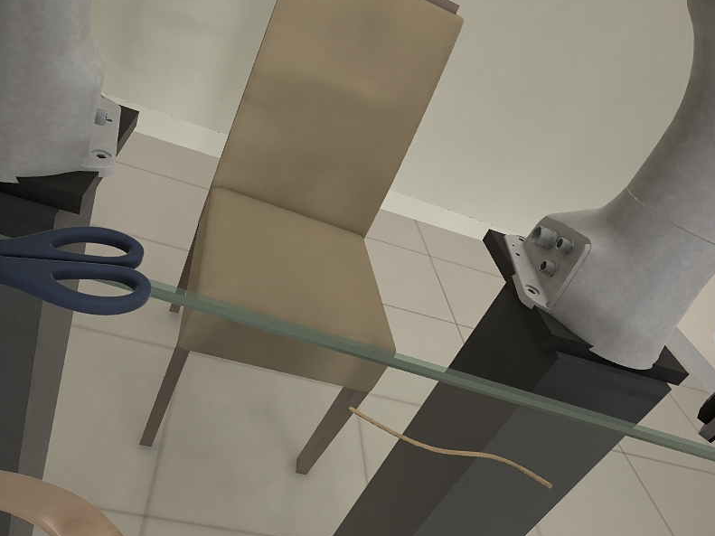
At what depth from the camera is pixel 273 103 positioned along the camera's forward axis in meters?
1.22

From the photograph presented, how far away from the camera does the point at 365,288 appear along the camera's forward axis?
118.6 centimetres

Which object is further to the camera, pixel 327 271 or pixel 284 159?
pixel 284 159

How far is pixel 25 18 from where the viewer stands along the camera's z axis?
0.36 m

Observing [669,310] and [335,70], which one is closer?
[669,310]

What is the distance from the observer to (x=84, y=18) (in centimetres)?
40.1

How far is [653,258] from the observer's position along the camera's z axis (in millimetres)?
536

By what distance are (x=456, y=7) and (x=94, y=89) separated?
1020mm

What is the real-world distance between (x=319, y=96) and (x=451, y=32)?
32.0 cm

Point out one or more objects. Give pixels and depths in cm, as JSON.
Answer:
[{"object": "scissors", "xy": [23, 254], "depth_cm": 27.9}, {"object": "marbled ring handle", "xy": [72, 512], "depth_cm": 24.4}]

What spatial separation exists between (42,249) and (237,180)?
1.02m

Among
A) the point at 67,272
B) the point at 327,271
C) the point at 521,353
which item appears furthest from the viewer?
the point at 327,271

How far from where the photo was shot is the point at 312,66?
121.4 centimetres

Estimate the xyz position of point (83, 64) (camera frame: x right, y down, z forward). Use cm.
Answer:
(-20.9, -15.5, 41.2)

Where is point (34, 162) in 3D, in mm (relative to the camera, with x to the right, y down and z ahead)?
(-249, -82, 414)

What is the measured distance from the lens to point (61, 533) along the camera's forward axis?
23.6 cm

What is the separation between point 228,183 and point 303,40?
0.35 metres

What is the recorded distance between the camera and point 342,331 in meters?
1.04
